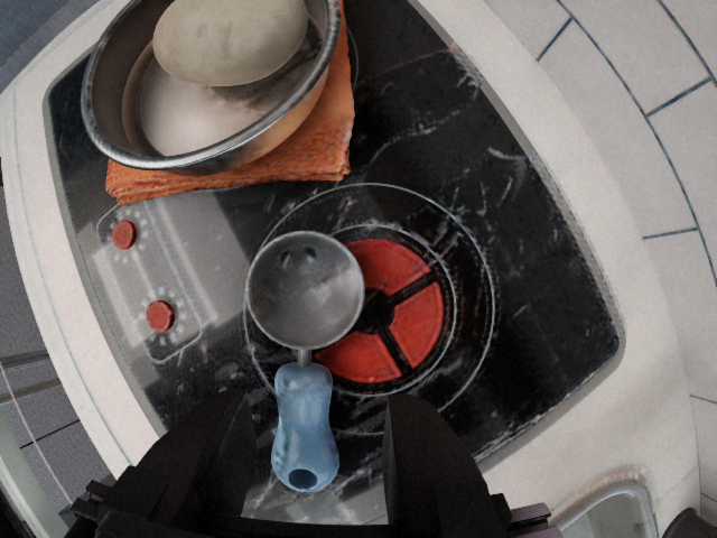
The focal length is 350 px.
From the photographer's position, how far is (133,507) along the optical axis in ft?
0.141

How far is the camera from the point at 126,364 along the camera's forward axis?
0.118m

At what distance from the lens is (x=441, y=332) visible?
0.397 ft

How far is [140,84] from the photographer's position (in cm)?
11.8

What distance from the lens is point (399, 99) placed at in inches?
4.92

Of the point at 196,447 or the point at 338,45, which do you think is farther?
the point at 338,45

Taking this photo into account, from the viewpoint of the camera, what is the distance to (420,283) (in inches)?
4.79

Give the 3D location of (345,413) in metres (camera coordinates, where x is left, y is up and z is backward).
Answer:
(0.005, -0.052, -0.119)

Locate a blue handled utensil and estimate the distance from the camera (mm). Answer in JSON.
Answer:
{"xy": [285, 285], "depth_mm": 117}

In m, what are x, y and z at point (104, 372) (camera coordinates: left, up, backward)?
(0.112, -0.046, -0.122)

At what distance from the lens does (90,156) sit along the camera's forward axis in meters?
0.122

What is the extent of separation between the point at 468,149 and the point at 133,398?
171 mm

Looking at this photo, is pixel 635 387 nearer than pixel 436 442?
No

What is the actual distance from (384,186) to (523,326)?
7.4cm

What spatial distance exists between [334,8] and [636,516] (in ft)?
0.927

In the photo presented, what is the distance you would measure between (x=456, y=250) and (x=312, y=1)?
0.361ft

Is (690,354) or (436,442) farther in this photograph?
(690,354)

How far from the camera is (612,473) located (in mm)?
122
